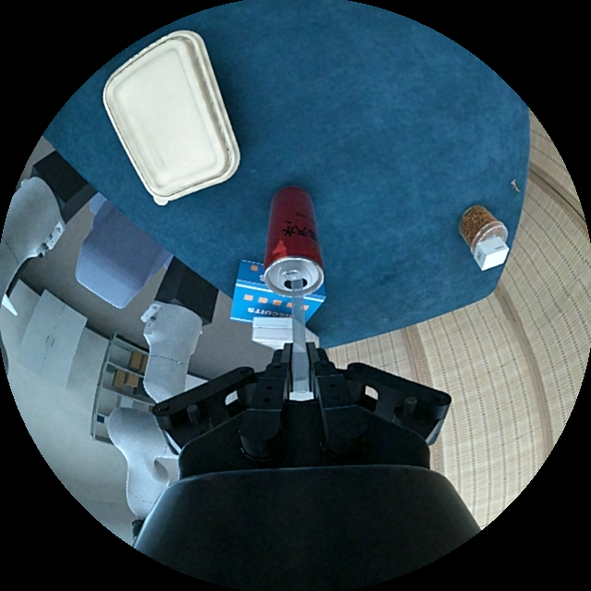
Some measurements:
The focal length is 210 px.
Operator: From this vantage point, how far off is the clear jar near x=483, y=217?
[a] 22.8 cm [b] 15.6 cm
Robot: a
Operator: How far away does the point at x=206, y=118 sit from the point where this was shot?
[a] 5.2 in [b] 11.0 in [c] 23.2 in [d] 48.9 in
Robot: a
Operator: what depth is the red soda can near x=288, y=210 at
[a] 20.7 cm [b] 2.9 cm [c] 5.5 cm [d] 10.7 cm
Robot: a
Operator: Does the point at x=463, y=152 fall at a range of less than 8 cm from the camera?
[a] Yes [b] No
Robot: b
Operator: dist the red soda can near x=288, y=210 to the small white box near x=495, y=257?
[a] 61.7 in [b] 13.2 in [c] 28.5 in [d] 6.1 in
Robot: b
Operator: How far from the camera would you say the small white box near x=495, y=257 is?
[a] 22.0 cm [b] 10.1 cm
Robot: a
